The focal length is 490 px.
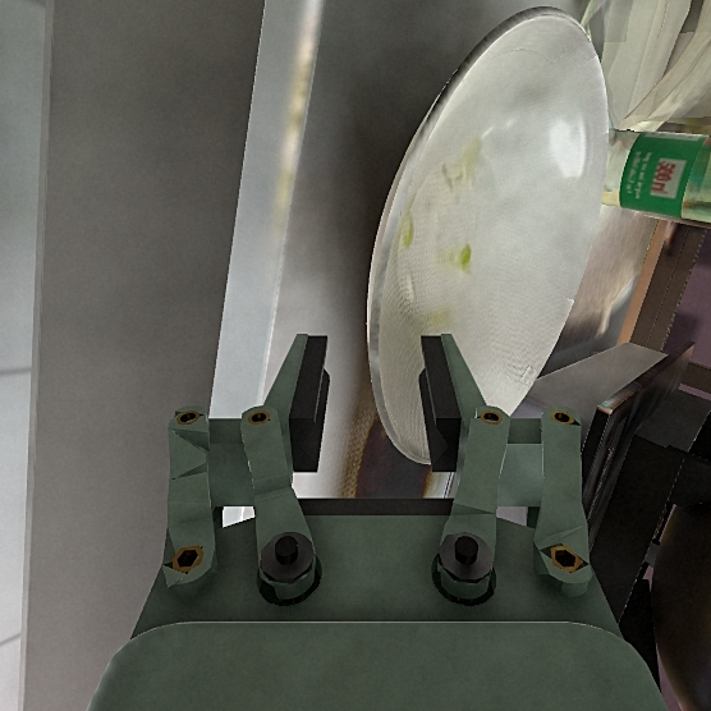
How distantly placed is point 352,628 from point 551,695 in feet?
0.102

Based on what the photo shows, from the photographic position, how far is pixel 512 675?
0.077 meters

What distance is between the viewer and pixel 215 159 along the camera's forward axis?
2.572 feet

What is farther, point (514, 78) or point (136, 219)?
point (136, 219)

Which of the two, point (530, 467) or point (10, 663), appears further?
point (10, 663)

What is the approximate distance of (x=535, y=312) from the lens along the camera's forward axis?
35.5 centimetres

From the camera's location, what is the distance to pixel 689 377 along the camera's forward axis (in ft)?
3.106

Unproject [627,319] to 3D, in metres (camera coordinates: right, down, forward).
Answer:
(0.517, -0.073, 0.899)

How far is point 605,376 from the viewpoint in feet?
1.555

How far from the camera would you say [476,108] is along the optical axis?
0.783 feet

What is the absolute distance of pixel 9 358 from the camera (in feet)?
2.848

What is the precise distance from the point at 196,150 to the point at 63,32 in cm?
22.0

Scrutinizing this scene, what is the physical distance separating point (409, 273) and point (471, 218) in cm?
6.5

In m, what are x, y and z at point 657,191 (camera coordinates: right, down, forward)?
(0.225, -0.123, 0.342)

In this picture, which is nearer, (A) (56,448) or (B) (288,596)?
(B) (288,596)

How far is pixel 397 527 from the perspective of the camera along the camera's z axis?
4.36 inches

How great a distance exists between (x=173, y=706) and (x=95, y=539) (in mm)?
974
